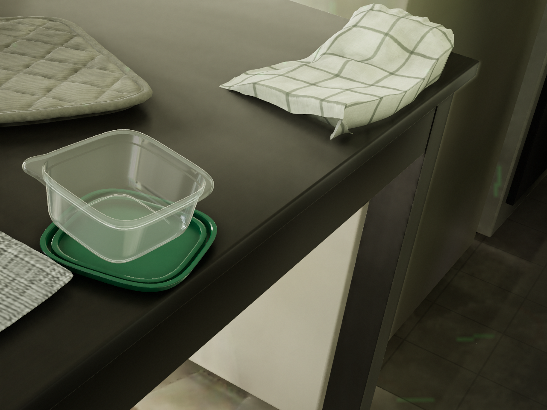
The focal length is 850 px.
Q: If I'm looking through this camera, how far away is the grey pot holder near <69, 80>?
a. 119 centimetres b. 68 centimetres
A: b
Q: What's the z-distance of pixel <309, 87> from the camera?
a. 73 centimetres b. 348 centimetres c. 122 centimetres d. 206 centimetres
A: a
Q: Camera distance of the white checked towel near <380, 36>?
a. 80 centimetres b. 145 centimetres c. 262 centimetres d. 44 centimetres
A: a
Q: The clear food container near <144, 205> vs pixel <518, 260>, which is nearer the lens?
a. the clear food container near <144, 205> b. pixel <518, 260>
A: a
